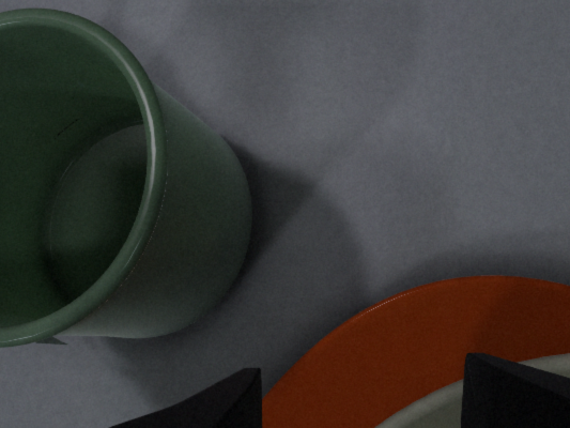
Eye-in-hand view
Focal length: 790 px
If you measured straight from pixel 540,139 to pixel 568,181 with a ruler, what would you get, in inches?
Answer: Roughly 0.6 inches in a straight line.
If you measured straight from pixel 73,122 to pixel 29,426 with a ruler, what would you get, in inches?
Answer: Roughly 4.2 inches in a straight line.
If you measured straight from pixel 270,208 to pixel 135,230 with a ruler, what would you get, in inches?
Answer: Roughly 3.2 inches in a straight line.
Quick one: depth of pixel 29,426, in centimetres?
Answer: The depth is 27.6 centimetres.
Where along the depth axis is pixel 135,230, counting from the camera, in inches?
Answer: It's about 7.4 inches away.
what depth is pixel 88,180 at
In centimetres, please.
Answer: Depth: 28.4 centimetres.
